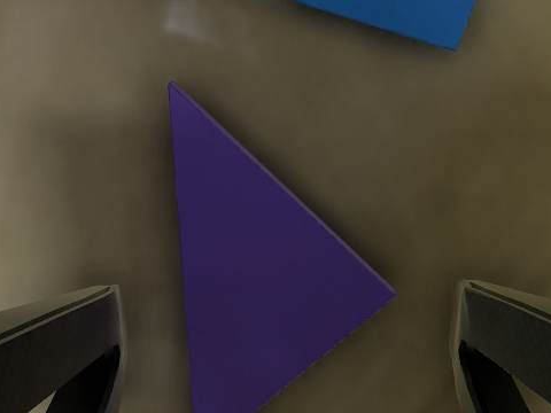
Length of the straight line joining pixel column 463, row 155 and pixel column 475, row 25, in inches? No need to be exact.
around 1 inch
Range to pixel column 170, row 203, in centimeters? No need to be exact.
around 10 centimeters
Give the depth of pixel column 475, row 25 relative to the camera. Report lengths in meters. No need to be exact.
around 0.09 meters
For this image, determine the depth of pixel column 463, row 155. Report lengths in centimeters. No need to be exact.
around 10 centimeters
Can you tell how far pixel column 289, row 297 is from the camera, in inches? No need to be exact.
around 4 inches
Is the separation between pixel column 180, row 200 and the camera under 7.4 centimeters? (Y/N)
N
